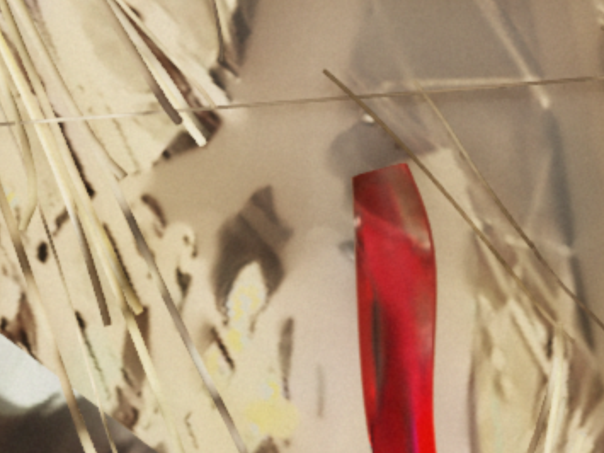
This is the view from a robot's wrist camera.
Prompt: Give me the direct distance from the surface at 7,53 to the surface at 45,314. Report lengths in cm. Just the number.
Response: 8.0

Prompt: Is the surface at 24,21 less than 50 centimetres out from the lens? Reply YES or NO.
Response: YES

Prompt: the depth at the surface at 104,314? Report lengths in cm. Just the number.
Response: 22.5

